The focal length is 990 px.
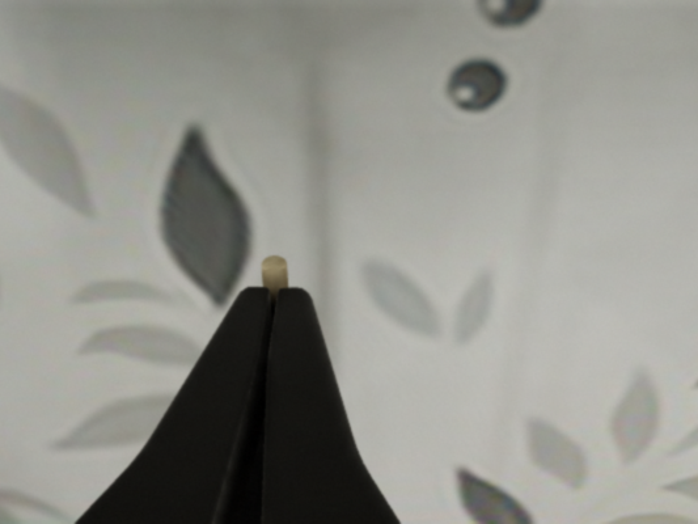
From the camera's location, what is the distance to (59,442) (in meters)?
0.20

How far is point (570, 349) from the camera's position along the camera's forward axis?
17.7 centimetres

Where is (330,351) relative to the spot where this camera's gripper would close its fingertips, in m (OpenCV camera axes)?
(0.005, 0.009, 0.061)

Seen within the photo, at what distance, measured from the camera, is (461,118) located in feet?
0.47

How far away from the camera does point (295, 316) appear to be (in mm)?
105

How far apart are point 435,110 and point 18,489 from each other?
0.13 meters

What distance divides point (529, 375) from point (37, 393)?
0.302 ft

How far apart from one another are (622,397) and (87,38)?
115 mm

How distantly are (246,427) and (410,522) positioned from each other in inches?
5.31

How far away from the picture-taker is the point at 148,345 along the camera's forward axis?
0.18 metres

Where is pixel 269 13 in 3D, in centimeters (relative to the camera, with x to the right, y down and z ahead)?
(-1.1, -3.3, 13.1)

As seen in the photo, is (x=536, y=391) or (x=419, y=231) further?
(x=536, y=391)

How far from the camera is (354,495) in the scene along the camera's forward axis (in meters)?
0.08

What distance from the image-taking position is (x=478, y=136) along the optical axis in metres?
0.14

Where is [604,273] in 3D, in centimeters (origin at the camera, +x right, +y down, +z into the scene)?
(4.2, 0.2, 16.4)

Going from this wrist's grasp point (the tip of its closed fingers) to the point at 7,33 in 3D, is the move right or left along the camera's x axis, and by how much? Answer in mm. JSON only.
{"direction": "left", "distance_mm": 38}

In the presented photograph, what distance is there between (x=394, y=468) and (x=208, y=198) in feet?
0.26

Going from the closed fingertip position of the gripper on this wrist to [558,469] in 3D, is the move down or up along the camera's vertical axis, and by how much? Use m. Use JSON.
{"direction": "down", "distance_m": 0.035}

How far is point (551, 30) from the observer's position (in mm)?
133

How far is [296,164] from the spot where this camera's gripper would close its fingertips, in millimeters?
38

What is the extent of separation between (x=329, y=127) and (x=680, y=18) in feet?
0.16

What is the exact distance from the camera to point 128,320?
0.17 m

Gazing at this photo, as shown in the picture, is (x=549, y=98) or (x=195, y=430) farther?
(x=549, y=98)

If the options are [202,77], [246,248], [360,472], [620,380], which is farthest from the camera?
[620,380]

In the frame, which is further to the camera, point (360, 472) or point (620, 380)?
point (620, 380)

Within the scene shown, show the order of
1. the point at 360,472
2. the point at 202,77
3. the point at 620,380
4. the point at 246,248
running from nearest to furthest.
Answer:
the point at 360,472 < the point at 202,77 < the point at 246,248 < the point at 620,380

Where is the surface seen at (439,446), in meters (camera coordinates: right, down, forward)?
(0.018, 0.037, 0.197)
